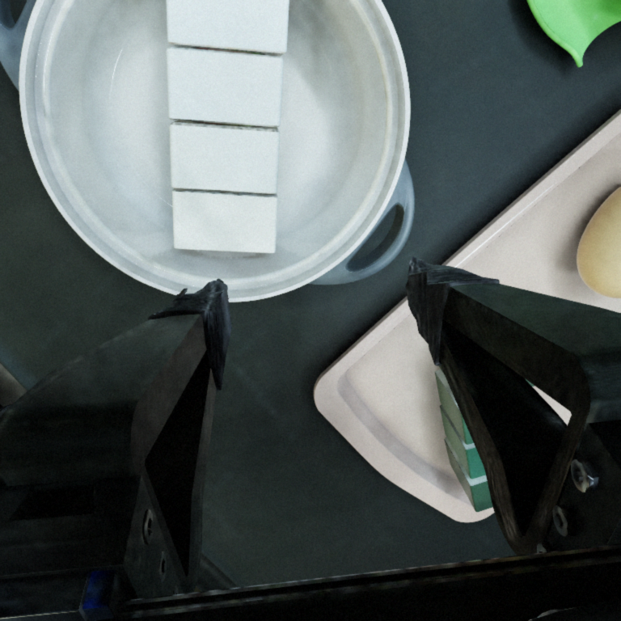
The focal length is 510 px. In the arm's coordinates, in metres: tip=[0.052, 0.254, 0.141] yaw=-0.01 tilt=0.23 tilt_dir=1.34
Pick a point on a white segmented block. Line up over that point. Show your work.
White segmented block: pixel (214, 98)
Spot straight below the gripper: (289, 208)
Error right in the image ≈ -0.024 m
Error up in the image ≈ 0.049 m
Image right, in the arm's axes = (cos(yaw), sin(yaw)) = (cos(-0.01), sin(-0.01)) = (1.000, -0.010)
Image up, in the arm's axes = (-sin(yaw), cos(yaw)) = (0.010, 1.000)
Move = error right · image right + error up · image up = -0.024 · (1.000, -0.010) + 0.049 · (0.010, 1.000) = (-0.024, 0.049) m
Target = tip + move = (0.052, 0.254) + (-0.024, 0.049) = (0.028, 0.303) m
Distance to move = √((-0.024)² + 0.049²) = 0.055 m
Lined up already (within 0.02 m)? 0.055 ≥ 0.02, so no
